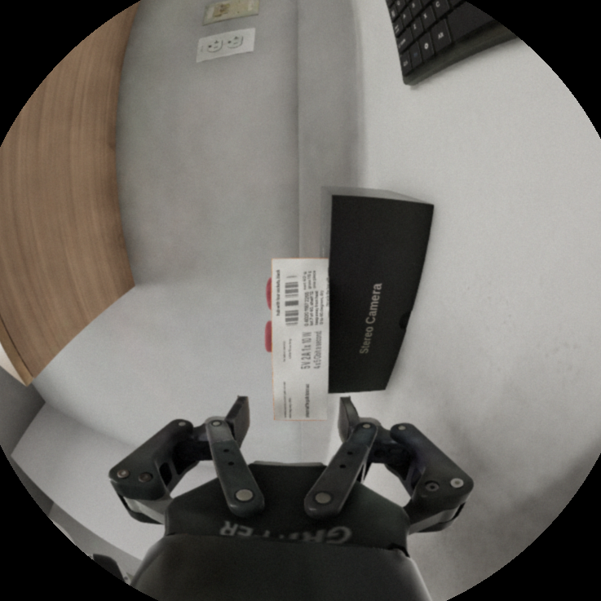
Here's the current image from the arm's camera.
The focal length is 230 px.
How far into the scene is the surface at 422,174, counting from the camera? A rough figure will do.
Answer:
Around 15 cm.
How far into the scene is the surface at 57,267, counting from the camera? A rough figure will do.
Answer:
Around 23 cm.
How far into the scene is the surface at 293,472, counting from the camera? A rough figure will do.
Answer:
Around 8 cm.
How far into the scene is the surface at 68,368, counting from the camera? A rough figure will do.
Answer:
Around 65 cm.
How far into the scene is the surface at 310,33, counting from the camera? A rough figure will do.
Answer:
Around 21 cm.
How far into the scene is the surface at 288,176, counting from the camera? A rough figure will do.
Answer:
Around 36 cm.
